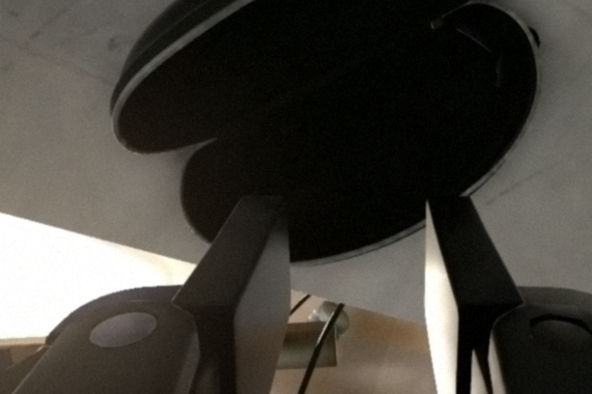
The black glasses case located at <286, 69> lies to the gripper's left.
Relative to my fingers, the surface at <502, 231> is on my right.
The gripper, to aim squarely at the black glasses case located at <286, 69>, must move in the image up.
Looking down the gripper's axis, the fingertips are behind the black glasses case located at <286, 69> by 15 cm.
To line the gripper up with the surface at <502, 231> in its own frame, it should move 7 cm to the right and 6 cm down.
